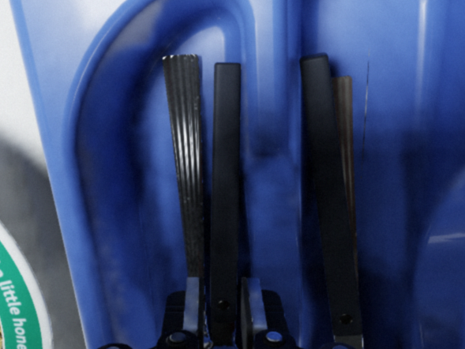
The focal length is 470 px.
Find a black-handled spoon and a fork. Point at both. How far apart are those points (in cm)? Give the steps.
Black-handled spoon: at (332, 192), depth ≈ 16.8 cm
Fork: at (223, 177), depth ≈ 18.2 cm
Offset in the image plane ≈ 3.9 cm
Depth offset = 18.2 - 16.8 = 1.4 cm
Distance = sqrt(offset in the image plane^2 + depth offset^2) = sqrt(3.9^2 + 1.4^2) = 4.1 cm
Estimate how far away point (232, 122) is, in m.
0.174
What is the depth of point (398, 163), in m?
0.179
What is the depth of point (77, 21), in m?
0.131
